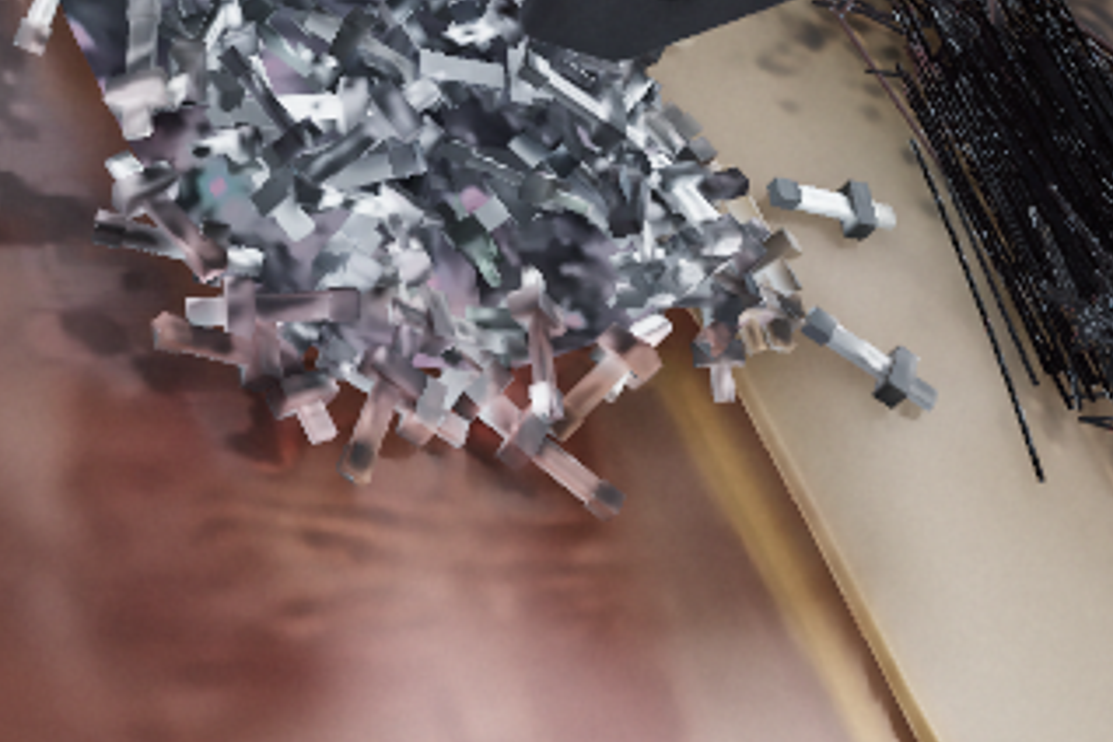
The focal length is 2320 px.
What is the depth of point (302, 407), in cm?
26.5
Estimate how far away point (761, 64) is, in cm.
33.7
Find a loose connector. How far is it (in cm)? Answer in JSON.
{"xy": [894, 390], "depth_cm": 30.2}
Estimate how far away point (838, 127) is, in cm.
33.5
